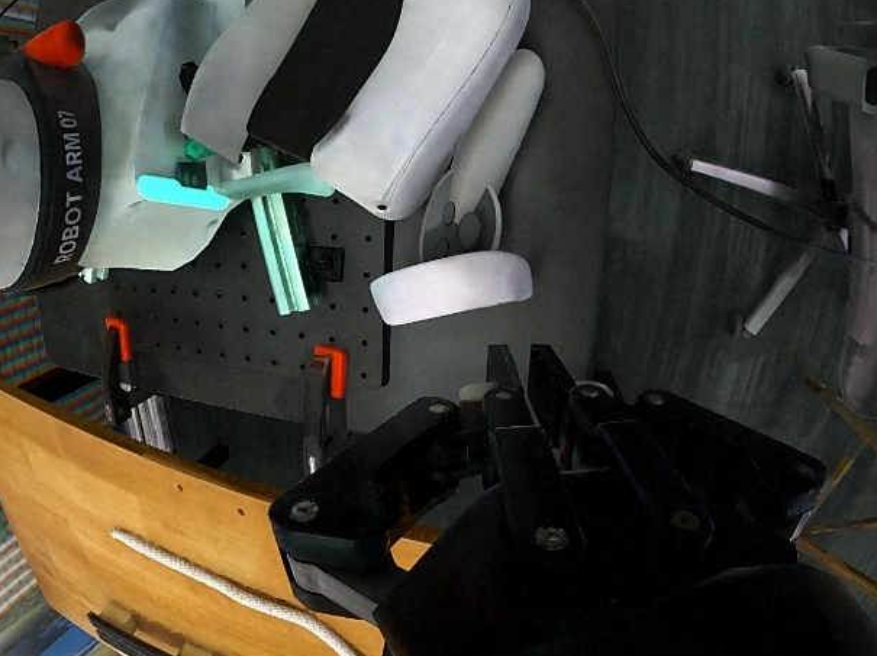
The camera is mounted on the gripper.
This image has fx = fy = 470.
Would you say the end effector should go up or down, in its camera view, to point directly at the controller at column 473, row 217?
up

Would you say the end effector should go up or down, in its camera view, to point directly at the headset at column 442, row 23?
up

Would you say the end effector should go up or down, in its camera view, to point directly at the surface at column 409, row 71?
up

How far ahead along the tool axis is the headset at column 442, row 23 from the TCP (metres)?
0.075

If the hand keeps moving straight where it points, how far until the fingertips are level with the controller at column 473, row 217 (metres)?
0.116

how far till the fingertips are even with the surface at column 409, row 71
I need it in metres.
0.076

Would the gripper have to move left or right to meet the headset at column 442, row 23?
left

